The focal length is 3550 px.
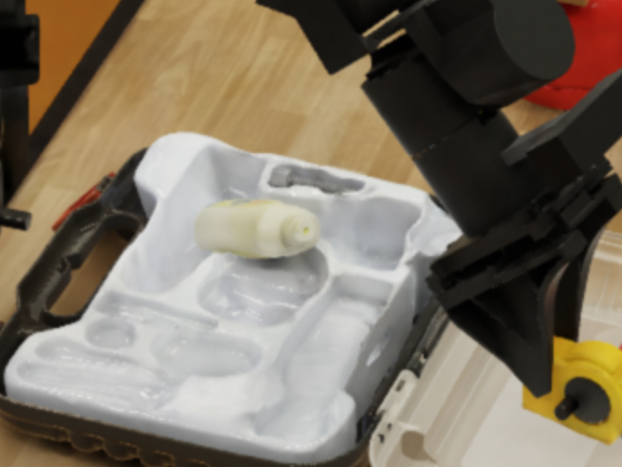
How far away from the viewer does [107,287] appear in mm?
2076

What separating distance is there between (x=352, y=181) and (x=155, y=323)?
176 millimetres

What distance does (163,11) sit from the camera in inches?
95.57

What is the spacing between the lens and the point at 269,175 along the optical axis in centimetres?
217.1

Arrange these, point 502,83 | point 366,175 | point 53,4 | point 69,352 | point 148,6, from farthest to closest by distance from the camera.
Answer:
point 53,4 > point 148,6 > point 366,175 > point 69,352 > point 502,83

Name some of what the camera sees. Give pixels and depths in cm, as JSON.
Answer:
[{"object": "pale yellow bottle", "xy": [222, 224], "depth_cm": 210.7}, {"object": "yellow toy tape measure", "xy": [608, 397], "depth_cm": 198.1}]

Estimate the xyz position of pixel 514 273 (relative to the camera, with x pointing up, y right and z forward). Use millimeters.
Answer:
(-22, 111, 1942)

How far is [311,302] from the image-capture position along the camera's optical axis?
206.9 centimetres

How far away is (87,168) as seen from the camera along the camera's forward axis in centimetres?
226.5

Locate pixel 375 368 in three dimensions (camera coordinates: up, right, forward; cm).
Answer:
(-7.8, 3.8, 206.2)

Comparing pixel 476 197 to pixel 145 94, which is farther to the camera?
pixel 145 94

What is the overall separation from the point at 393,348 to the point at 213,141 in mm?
195

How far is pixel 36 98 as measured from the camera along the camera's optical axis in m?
3.672

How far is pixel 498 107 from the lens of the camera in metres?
1.932

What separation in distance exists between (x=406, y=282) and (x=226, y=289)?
0.350ft

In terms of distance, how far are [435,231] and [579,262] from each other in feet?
0.559

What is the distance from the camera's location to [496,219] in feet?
6.391

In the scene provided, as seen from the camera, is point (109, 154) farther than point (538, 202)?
Yes
